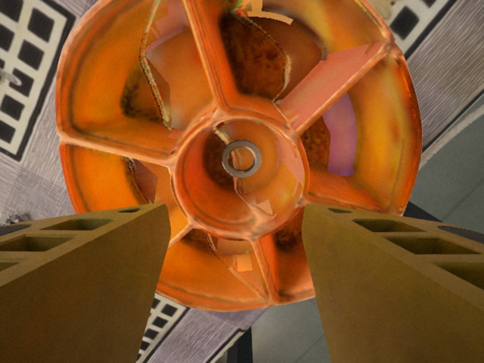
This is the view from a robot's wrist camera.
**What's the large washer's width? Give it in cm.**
3.0 cm.

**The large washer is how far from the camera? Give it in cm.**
16.8 cm.

